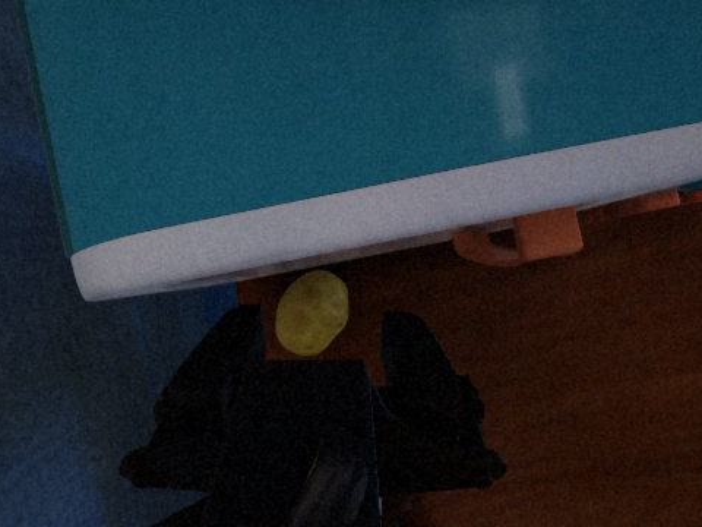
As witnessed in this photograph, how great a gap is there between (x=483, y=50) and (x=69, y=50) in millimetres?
94

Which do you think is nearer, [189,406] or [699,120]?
[699,120]

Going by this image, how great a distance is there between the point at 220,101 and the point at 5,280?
0.618 ft

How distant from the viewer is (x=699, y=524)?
9.81 inches

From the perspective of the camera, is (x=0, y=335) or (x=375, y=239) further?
(x=0, y=335)

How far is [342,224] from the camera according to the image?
0.09 meters

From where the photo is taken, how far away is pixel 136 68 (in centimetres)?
9.4

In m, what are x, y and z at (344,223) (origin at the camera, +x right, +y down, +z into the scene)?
(-0.002, -0.009, 0.093)

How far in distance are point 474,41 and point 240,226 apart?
0.212 feet

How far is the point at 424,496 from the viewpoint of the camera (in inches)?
9.60

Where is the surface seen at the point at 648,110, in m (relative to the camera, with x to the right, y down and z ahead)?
(0.064, -0.033, 0.093)

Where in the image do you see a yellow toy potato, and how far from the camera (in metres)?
(302, 328), 0.211 metres

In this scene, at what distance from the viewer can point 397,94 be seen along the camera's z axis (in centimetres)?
9.3

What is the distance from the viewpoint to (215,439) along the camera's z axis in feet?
0.35

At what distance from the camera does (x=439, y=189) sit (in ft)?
0.30

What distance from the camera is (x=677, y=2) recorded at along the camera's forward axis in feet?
0.31

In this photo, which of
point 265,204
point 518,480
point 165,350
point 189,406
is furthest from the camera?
point 165,350
